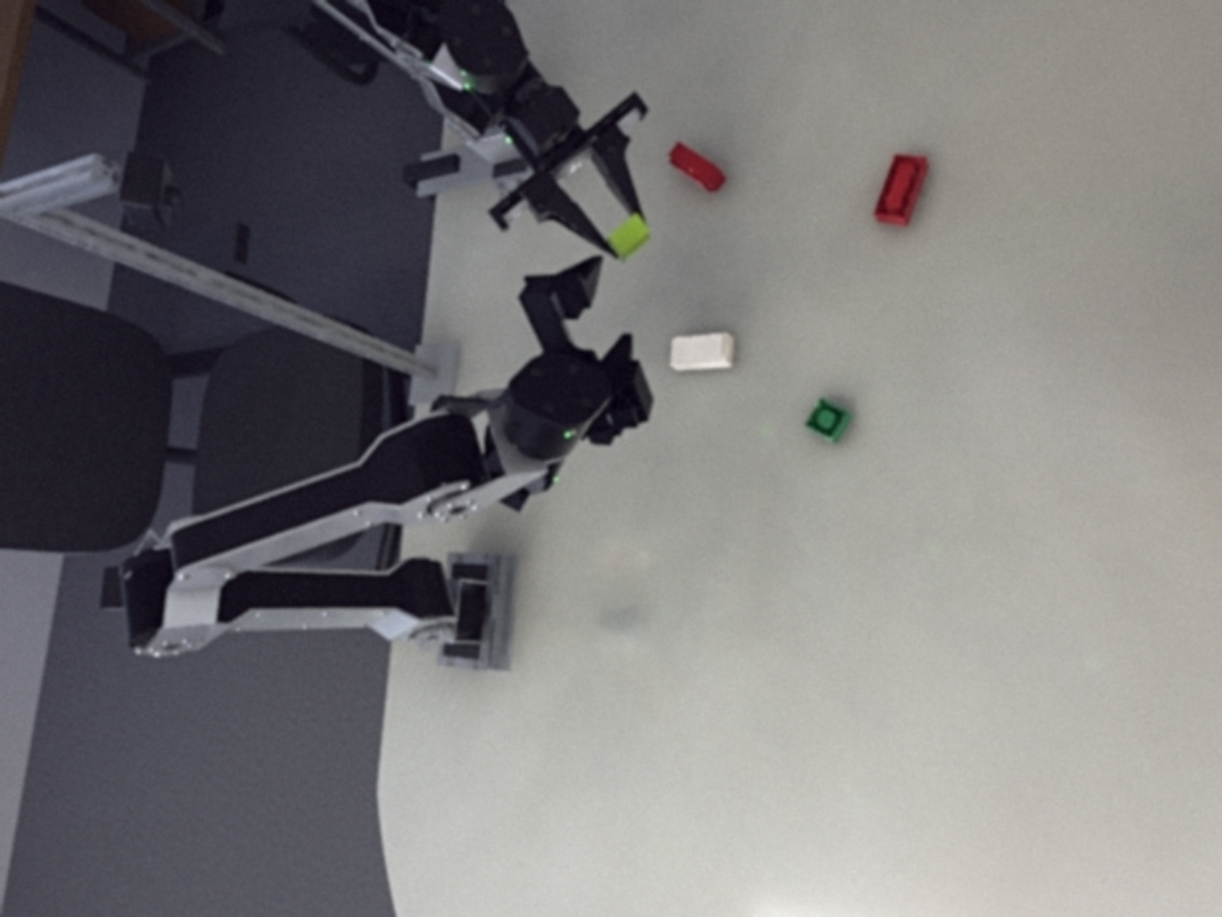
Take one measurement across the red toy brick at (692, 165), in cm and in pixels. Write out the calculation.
Real size ≈ 7.0 cm
Edge pixels: (670, 151), (722, 185)
Apparent size = √((722 − 670)² + (185 − 151)²) = 62 px
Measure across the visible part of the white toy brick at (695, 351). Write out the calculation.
Real size ≈ 6.6 cm
Edge pixels: (671, 353), (733, 349)
Apparent size = √((733 − 671)² + (353 − 349)²) = 62 px
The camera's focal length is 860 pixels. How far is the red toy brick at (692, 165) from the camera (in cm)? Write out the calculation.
Depth = focal length × real size / apparent size = 860 × 7.0 / 62 = 97.1 cm
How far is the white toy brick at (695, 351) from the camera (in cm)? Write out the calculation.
Depth = focal length × real size / apparent size = 860 × 6.6 / 62 = 91.5 cm
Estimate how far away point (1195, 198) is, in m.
0.732
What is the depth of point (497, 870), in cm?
93.9
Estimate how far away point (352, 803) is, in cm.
200.4
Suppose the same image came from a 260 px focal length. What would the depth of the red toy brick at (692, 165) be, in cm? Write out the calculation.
Depth = focal length × real size / apparent size = 260 × 7.0 / 62 = 29.4 cm
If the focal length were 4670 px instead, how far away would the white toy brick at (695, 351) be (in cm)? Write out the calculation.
Depth = focal length × real size / apparent size = 4670 × 6.6 / 62 = 497.1 cm
